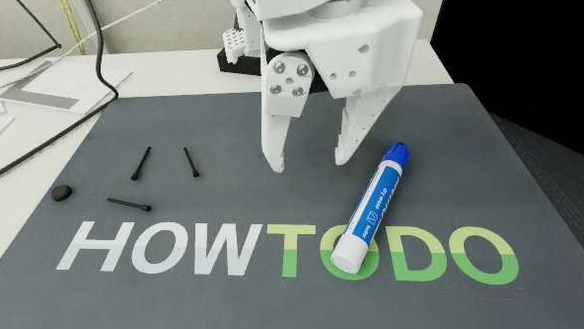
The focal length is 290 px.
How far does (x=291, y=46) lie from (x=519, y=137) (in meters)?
1.564

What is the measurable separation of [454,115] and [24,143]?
1.469 feet

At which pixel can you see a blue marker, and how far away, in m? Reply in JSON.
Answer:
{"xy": [381, 197], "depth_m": 0.211}

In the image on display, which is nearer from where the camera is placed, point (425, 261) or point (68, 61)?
point (425, 261)

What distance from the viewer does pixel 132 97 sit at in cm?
34.7

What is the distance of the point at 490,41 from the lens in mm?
1309

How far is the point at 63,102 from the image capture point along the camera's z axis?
34.8cm

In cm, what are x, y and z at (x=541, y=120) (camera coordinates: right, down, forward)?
(105.0, -18.4, 129.7)

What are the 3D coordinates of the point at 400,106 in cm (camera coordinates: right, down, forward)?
(11.1, -6.0, 31.3)

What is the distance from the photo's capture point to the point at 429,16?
1.679 ft

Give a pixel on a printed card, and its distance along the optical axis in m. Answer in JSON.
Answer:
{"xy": [85, 84], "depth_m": 0.375}

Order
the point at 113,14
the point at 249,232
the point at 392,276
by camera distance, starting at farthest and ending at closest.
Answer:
the point at 113,14
the point at 249,232
the point at 392,276

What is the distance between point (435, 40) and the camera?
1.491 meters

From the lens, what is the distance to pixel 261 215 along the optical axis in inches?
8.83

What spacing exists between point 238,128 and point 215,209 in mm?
100

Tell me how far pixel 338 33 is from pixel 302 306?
15.2 centimetres

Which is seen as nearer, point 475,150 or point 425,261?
point 425,261

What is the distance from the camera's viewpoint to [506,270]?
190 millimetres

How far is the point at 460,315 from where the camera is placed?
17.2 cm
